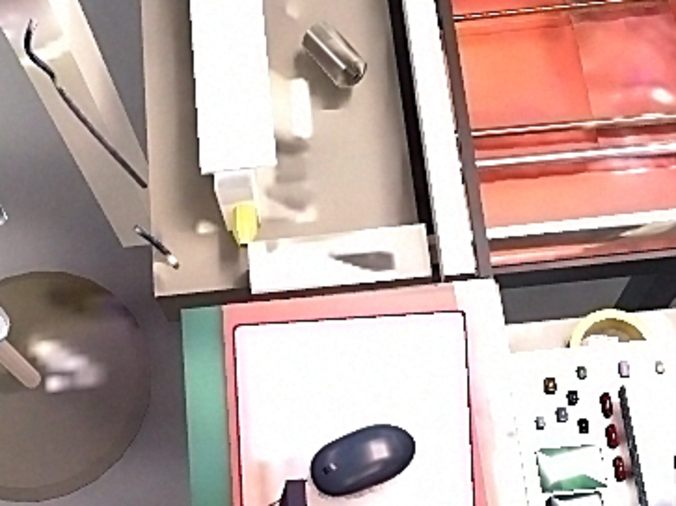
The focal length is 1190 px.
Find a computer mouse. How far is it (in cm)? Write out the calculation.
Location: (356, 456)
Endpoints: (311, 479), (413, 438)
Size in the image = sqrt((413 - 311)^2 + (479 - 438)^2) = 110 px
True size ≈ 11.6 cm
Distance = focal length * true size / size in the image = 1190 * 11.6 / 110 = 125.5 cm
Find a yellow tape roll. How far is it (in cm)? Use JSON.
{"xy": [594, 320], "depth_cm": 138.2}
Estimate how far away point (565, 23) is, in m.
1.655
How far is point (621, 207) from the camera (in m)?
1.545
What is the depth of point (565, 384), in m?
1.292
